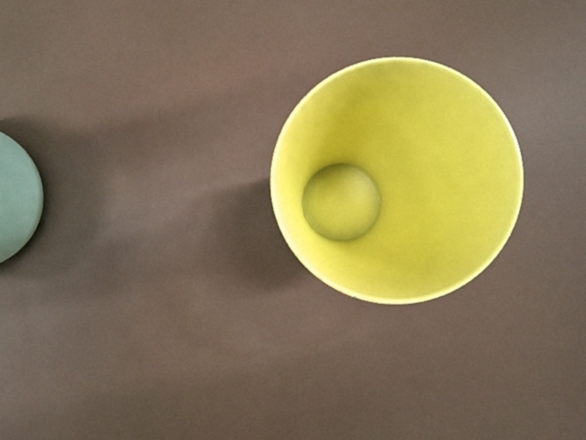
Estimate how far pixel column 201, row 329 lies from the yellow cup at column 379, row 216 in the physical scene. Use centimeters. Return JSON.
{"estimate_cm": 14.5}
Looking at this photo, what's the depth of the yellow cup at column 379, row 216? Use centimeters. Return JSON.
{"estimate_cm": 14.8}
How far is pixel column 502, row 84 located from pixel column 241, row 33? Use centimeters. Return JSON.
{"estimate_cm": 18.1}
